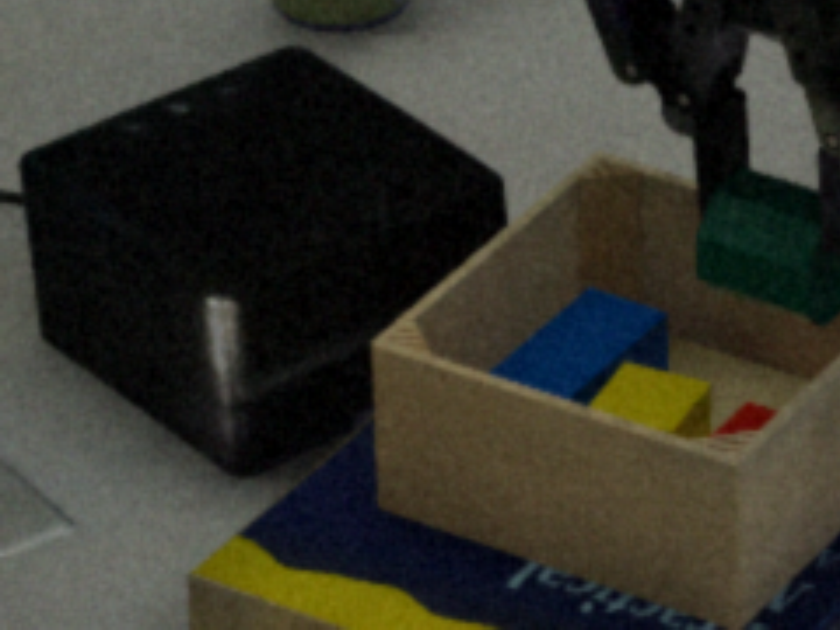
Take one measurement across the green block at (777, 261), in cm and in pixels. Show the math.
True span ≈ 3.9 cm
Opposite edges: (762, 307), (802, 186)
Span in the image = √((802 - 762)² + (307 - 186)²) = 127 px
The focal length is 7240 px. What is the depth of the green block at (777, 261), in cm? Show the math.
Distance = focal length · true span / span in the image = 7240 · 3.9 / 127 = 222.3 cm
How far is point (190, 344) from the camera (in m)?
2.31
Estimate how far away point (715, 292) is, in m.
2.29
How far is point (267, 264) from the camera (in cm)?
230.8
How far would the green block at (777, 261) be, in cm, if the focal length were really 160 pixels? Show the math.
Distance = focal length · true span / span in the image = 160 · 3.9 / 127 = 4.9 cm
